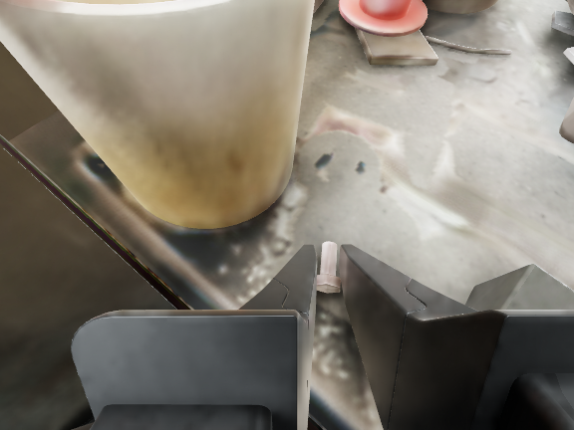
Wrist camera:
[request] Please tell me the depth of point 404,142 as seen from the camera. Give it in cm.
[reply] Maybe 14.6 cm.
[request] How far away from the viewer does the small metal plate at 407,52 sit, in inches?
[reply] Close to 6.7 in.
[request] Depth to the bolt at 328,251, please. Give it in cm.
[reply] I'd estimate 11.0 cm.
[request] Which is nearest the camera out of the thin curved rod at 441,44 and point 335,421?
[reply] Looks like point 335,421.
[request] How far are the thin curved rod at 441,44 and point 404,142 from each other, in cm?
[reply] Around 8.5 cm, point to point.
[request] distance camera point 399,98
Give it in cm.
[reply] I'd say 16.0 cm.
